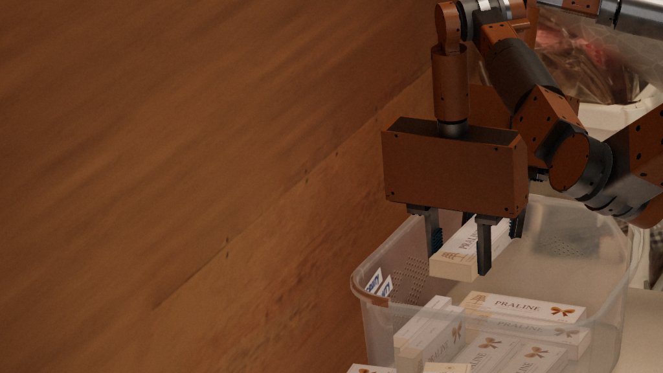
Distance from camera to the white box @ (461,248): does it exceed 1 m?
Yes.
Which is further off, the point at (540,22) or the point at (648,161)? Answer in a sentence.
Measured from the camera, the farther of the point at (540,22) and the point at (648,161) is the point at (540,22).
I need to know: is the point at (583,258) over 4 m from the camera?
No.
